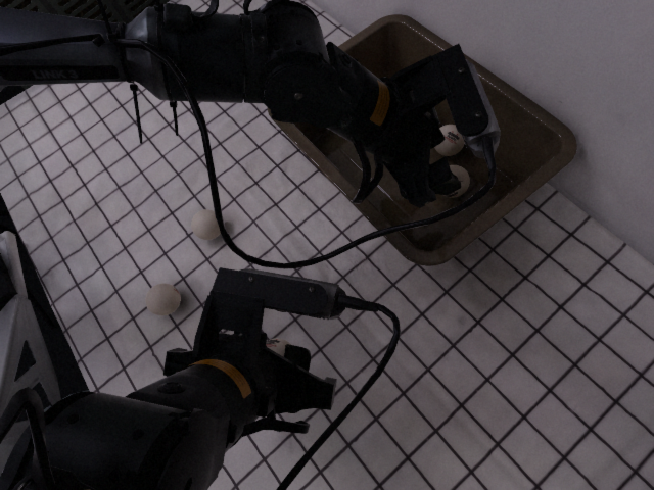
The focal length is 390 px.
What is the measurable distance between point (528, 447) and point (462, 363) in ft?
0.320

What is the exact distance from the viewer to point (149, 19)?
9.40 inches

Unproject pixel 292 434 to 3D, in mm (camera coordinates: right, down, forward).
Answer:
(-37, 206, 422)

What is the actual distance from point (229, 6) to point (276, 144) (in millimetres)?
331

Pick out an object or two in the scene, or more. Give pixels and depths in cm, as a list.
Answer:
- white table tennis ball (164, 305): 46.4 cm

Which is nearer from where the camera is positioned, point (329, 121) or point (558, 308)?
point (329, 121)

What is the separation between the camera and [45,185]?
60.5cm

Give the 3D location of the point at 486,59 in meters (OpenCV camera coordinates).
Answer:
(0.186, -0.215, 0.451)

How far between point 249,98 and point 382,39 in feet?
1.073

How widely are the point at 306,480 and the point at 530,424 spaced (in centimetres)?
23.8

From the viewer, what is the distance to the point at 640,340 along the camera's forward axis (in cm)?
41.1

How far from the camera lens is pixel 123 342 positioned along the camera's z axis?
49.0 cm

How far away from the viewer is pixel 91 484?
0.474ft

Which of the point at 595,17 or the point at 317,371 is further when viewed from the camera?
the point at 317,371

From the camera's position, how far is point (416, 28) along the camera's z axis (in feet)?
1.641

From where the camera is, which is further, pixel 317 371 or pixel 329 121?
pixel 317 371

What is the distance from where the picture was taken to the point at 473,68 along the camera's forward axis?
31.5 centimetres

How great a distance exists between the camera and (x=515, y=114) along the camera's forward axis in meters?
0.446
